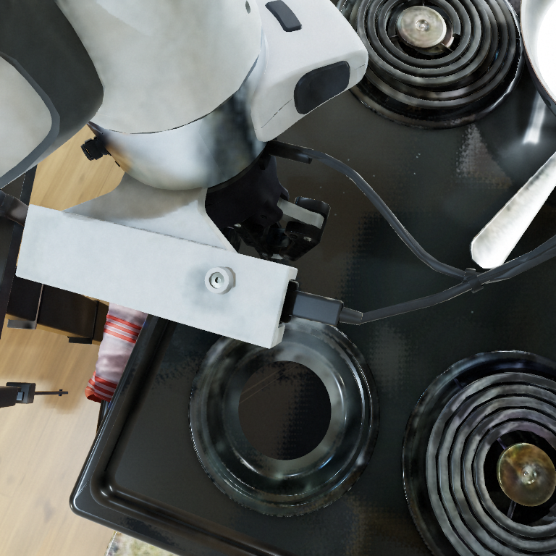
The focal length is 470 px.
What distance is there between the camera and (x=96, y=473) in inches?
16.71

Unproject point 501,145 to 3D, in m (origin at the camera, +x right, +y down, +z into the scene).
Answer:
(0.246, -0.146, 0.519)

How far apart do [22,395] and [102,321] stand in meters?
0.44

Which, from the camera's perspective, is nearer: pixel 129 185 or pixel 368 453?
pixel 129 185

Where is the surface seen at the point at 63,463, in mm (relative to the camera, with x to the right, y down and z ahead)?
(-590, 510, 1292)

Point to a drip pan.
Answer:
(269,486)

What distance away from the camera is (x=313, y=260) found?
485mm

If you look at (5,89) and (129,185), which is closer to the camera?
(5,89)

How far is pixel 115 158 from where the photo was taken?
21.9 centimetres

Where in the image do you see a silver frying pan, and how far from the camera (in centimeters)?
[517, 211], 39.4 centimeters

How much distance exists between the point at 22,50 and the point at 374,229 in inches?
16.16

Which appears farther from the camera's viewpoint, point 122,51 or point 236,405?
point 236,405

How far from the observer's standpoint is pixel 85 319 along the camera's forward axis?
893mm

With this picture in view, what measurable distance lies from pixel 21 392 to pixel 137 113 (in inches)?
19.15

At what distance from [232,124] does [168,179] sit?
1.61 inches

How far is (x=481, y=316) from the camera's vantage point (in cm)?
47.5

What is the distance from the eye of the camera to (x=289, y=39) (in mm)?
208

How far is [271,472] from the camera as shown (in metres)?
0.46

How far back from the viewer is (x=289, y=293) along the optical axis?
208mm

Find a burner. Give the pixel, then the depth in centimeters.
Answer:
(429,29), 51.9 centimeters
